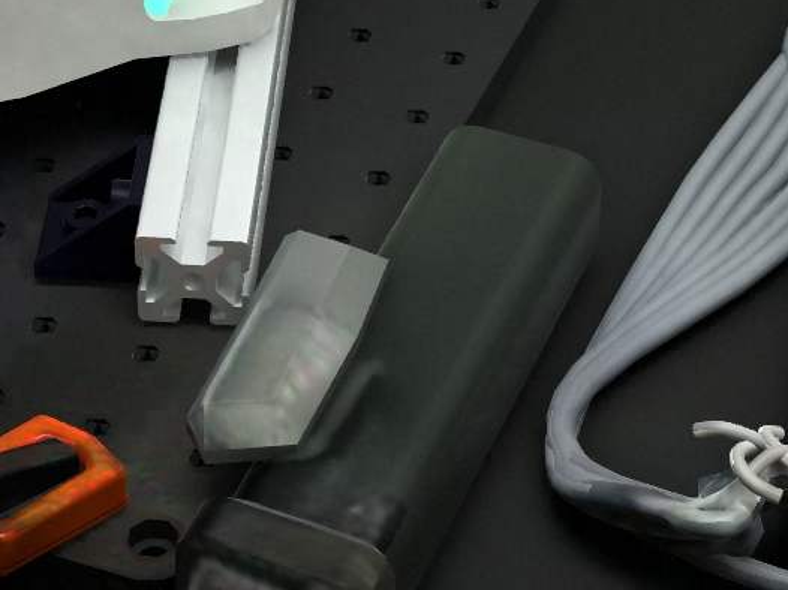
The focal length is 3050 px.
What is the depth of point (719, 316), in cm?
72.1
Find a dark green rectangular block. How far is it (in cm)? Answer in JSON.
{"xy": [492, 228], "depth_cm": 69.0}
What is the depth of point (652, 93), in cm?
78.5
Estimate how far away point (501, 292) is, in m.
0.675
